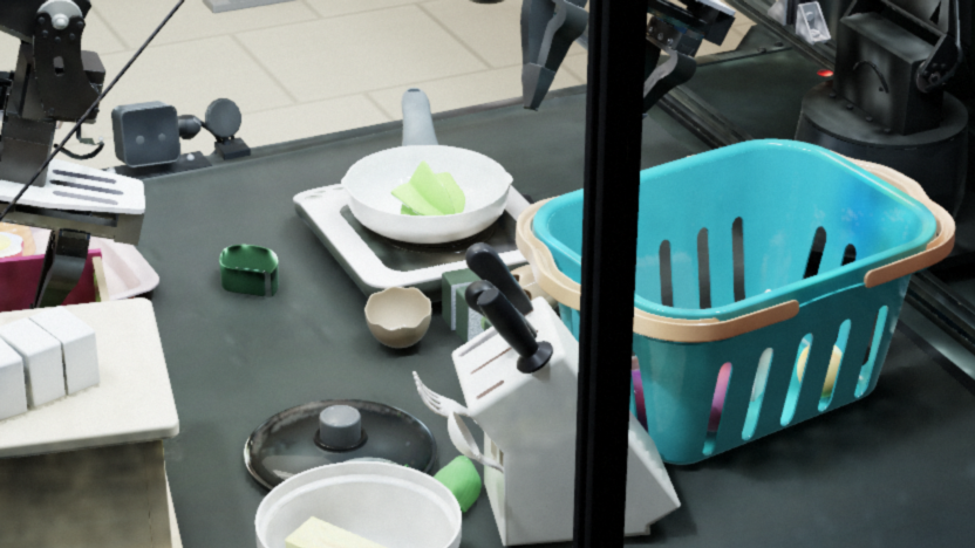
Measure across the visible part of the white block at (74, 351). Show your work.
True size ≈ 5.0 cm
Edges: (53, 308), (91, 386)
Size in the image = √((91 - 53)² + (386 - 308)²) = 87 px
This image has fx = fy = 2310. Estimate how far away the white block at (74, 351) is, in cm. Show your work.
Depth = focal length × true size / size in the image = 2310 × 5.0 / 87 = 132.8 cm
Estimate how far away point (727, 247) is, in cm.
158.3
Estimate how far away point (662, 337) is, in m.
1.36
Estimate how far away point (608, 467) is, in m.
1.16
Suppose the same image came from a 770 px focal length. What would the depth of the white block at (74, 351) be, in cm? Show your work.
Depth = focal length × true size / size in the image = 770 × 5.0 / 87 = 44.3 cm
